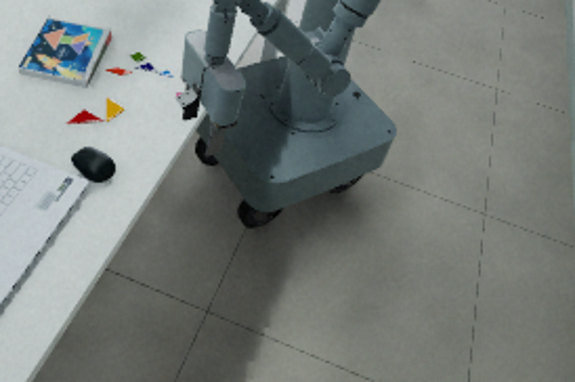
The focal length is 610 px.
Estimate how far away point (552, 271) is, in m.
2.163
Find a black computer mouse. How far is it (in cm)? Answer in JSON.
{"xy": [95, 166], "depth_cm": 120.4}
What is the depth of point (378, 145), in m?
1.967
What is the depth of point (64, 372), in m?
1.667
